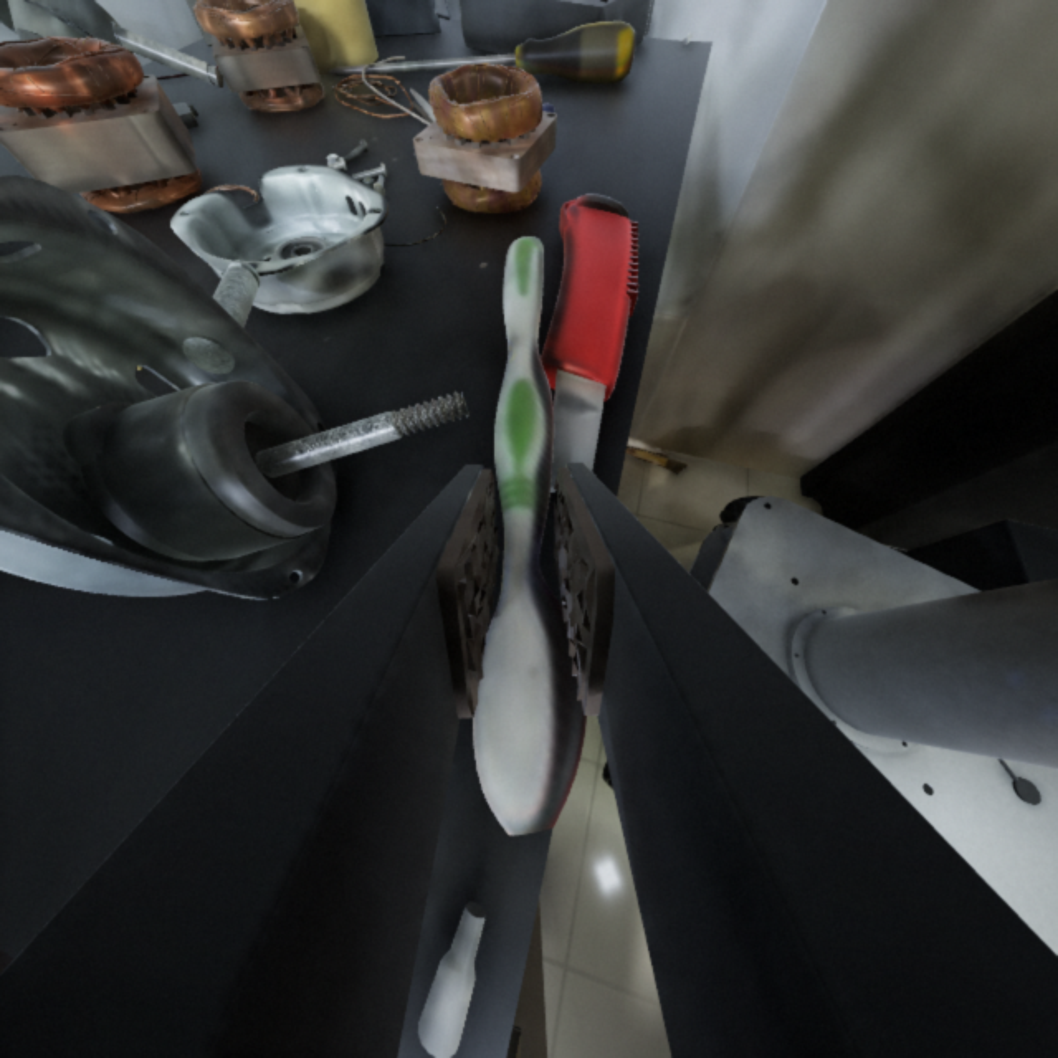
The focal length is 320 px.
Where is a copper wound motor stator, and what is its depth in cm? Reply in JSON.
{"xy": [513, 142], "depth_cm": 18.1}
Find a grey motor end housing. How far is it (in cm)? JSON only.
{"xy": [300, 225], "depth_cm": 18.5}
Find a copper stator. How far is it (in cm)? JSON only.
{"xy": [255, 60], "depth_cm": 24.4}
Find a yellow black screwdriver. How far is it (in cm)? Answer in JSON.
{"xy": [615, 50], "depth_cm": 28.1}
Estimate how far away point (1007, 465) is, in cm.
56.2
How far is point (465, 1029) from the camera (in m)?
0.07
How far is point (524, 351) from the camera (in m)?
0.11
